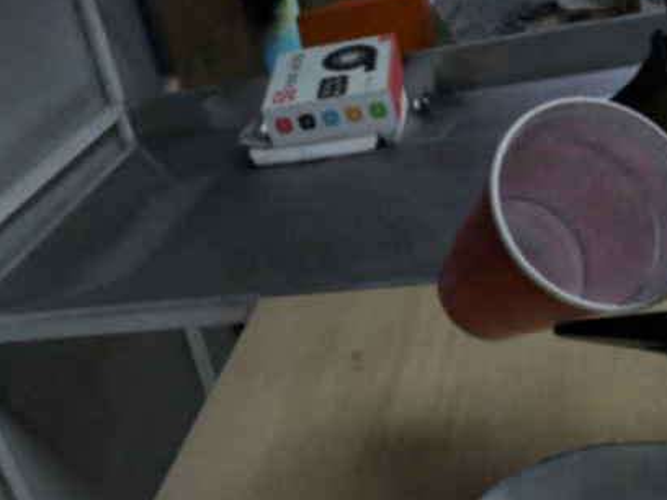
closest between the red cup @ <592, 213> and the spot at pixel <502, 424>: The red cup @ <592, 213>
3D dist the spot at pixel <563, 203> to the spot at pixel <574, 492>: 15 cm
camera-to-spot at pixel <90, 321> distance: 90 cm
the spot at pixel <358, 397> or the spot at pixel <272, 170> in front: The spot at pixel <358, 397>
the spot at pixel <540, 36> distance from the red cup @ <592, 213>: 82 cm
